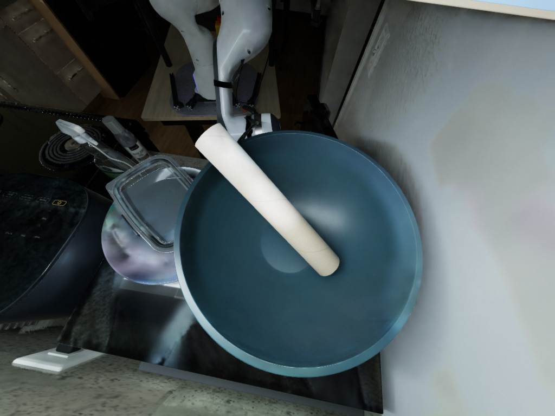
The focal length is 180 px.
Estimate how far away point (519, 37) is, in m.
0.19
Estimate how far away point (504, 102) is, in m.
0.19
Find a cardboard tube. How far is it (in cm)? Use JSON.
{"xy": [228, 150], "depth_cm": 21.2}
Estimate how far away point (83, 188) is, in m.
0.35
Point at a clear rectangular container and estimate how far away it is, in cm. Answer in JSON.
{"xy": [152, 187], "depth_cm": 35.0}
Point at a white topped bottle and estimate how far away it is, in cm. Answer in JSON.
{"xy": [126, 143], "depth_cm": 59.2}
